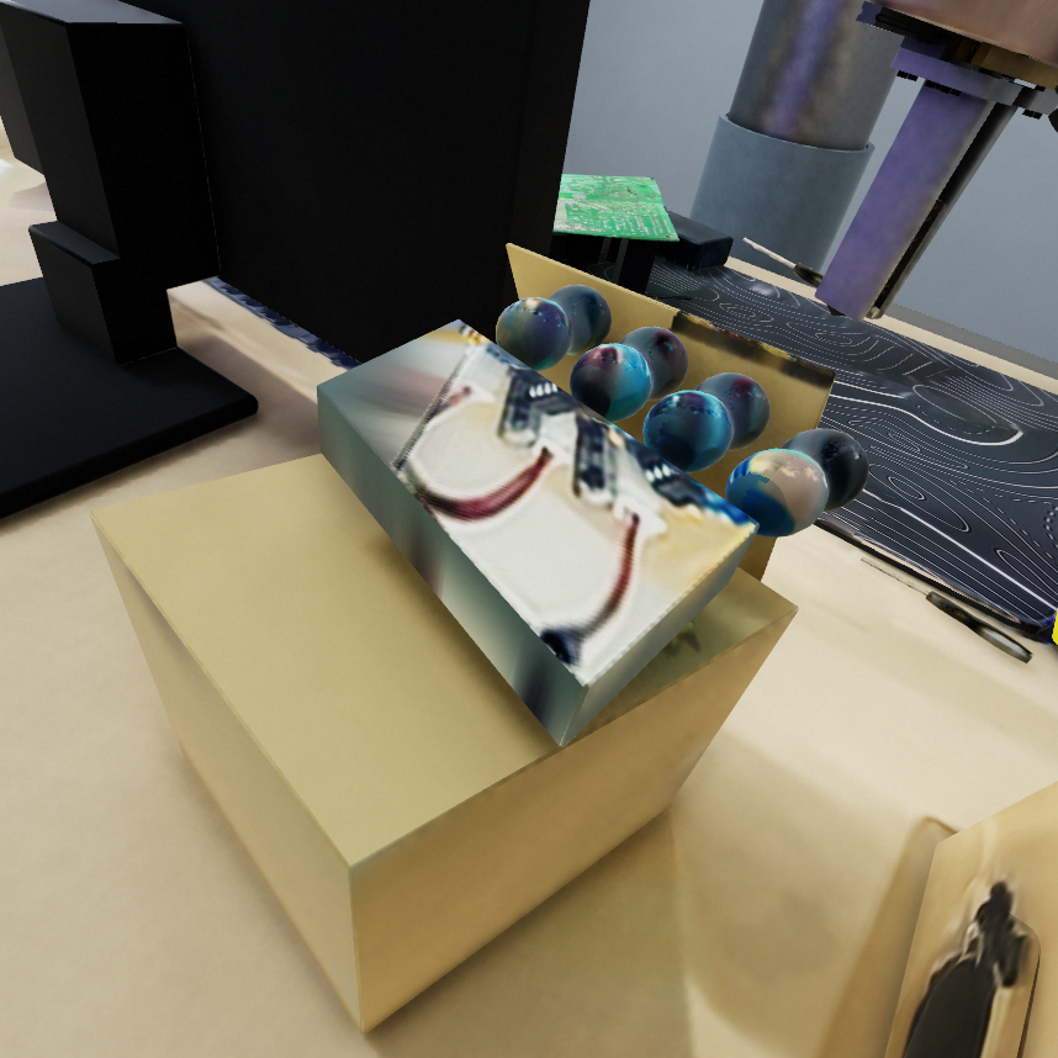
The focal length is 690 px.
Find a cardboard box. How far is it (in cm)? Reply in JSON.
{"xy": [606, 587], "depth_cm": 10.9}
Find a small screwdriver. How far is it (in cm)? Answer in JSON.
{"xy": [1001, 643], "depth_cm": 30.8}
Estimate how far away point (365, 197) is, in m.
0.286
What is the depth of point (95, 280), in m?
0.329
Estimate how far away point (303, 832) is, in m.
0.117
